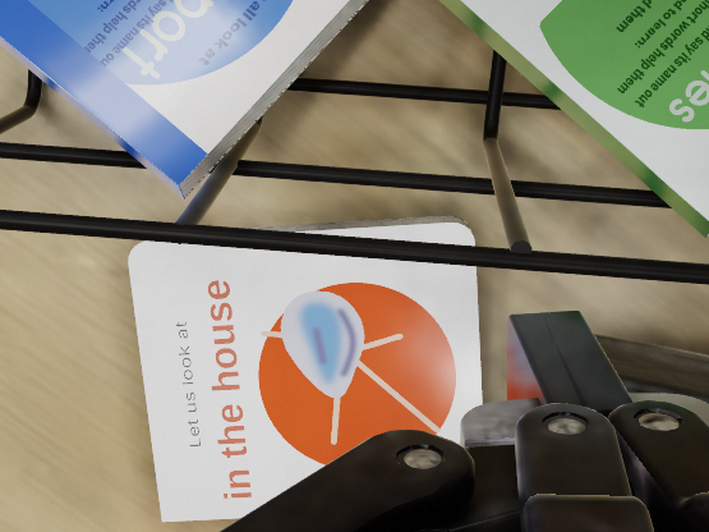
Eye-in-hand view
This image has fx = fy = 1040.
**Question:** Find the depth of the point at (x=516, y=72).
**Answer:** roughly 29.9 cm

**Question:** quick q: the black wire holder @ (x=229, y=166) under 50 cm from the cam?
**Answer:** yes

**Question:** the camera and the point at (x=95, y=244) more than 21 cm apart?
**Answer:** yes

**Question:** depth from camera for the point at (x=682, y=41)
**Answer:** roughly 25.1 cm

**Question:** how far away is the point at (x=437, y=458) from the camera in this shot
**Answer:** roughly 12.0 cm

